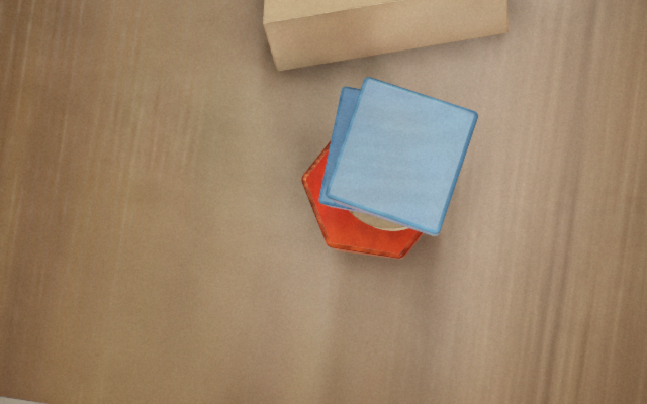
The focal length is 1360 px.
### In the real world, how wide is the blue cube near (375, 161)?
roughly 2.7 cm

